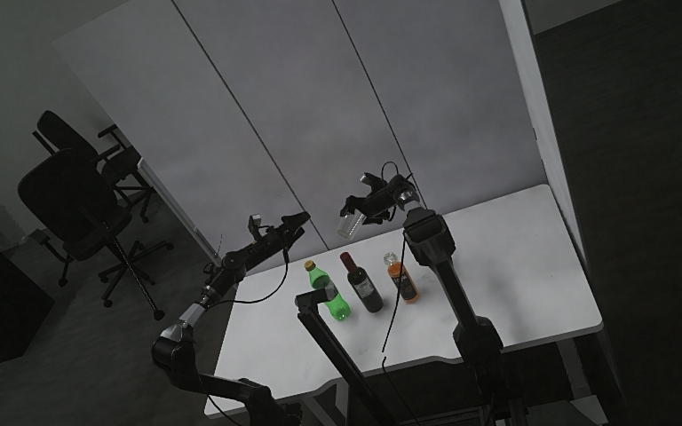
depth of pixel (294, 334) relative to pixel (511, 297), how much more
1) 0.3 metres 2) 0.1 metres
1
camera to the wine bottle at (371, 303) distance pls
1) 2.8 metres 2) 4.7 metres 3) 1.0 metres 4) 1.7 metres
4
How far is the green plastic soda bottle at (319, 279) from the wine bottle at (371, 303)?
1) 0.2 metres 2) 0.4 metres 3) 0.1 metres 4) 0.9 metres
1
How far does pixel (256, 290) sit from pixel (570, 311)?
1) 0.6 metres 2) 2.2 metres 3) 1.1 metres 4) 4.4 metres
3
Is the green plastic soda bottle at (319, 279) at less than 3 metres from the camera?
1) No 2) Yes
2
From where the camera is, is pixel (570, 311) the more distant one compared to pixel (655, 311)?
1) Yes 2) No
2
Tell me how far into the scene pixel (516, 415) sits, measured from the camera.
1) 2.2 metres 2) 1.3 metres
2
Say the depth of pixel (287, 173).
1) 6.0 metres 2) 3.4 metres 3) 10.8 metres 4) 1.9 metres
4
